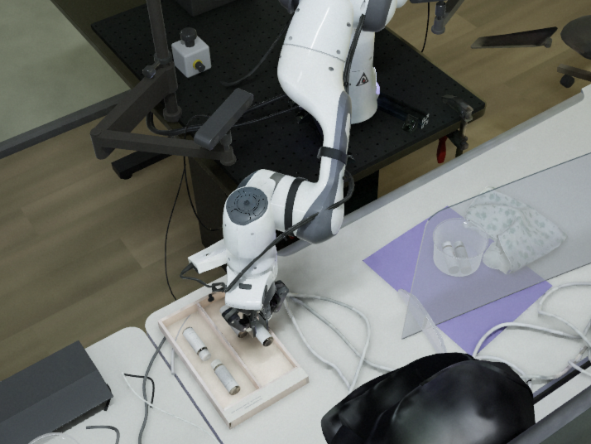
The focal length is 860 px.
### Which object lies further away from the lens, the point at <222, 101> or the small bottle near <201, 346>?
the point at <222, 101>

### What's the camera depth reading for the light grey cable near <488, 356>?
1.69 m

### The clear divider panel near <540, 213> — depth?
1.59 m

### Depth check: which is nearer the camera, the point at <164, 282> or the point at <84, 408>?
the point at <84, 408>

